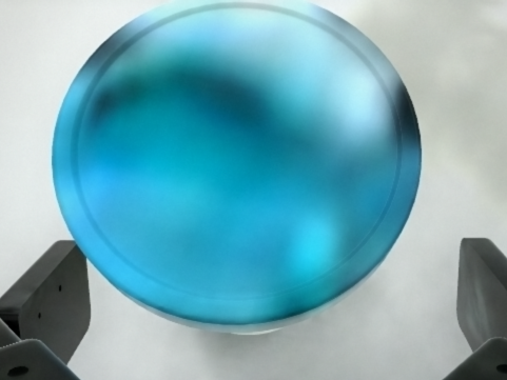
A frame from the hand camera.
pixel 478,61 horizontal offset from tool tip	Right 6.9 cm
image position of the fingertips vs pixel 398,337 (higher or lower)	Higher
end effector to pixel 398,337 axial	1.8 cm
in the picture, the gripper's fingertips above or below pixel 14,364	Above
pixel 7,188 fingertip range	9.6 cm
